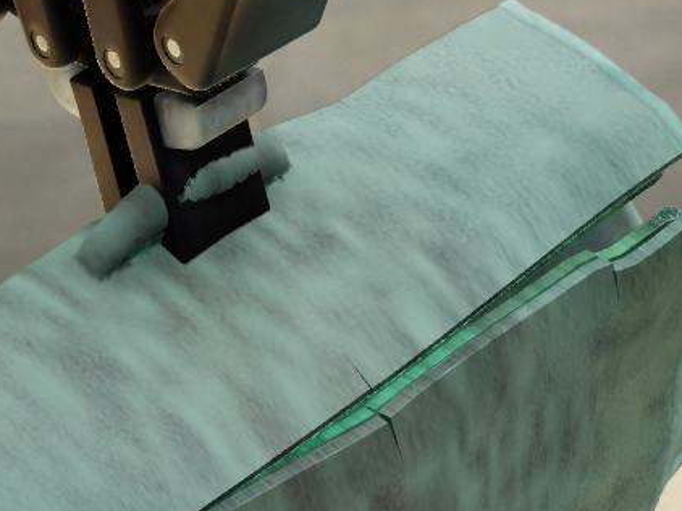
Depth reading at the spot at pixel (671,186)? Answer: It's 103.6 cm away.
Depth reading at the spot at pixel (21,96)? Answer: It's 96.0 cm away.
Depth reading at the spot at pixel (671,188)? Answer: It's 103.7 cm away.
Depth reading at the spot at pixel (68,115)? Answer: It's 96.9 cm away.
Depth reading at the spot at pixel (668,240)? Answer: It's 60.8 cm away.
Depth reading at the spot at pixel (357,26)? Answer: It's 96.5 cm away.
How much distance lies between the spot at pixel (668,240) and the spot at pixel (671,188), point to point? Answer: 43.2 cm or so.
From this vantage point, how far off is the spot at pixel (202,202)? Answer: It's roughly 57.3 cm from the lens.
